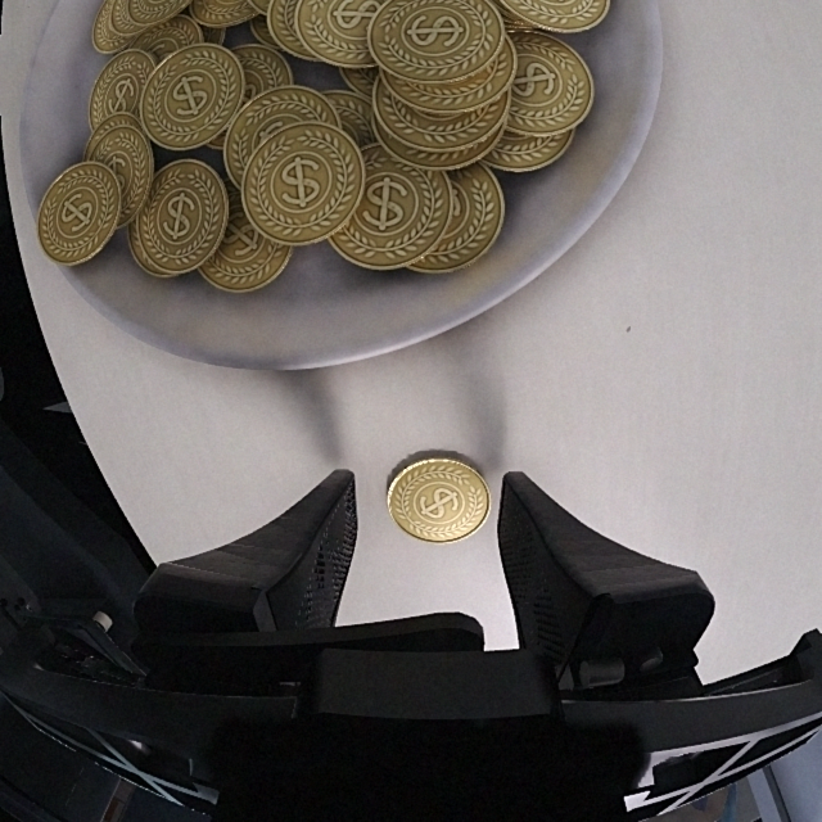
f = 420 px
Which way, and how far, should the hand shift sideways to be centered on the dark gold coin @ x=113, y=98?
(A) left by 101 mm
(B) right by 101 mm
A
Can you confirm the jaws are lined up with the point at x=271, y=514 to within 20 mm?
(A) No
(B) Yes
A
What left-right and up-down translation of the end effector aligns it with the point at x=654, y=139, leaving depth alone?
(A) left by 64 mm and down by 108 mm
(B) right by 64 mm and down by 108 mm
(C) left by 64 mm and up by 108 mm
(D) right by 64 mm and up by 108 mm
D
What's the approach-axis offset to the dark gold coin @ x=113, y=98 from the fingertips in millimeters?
6 mm
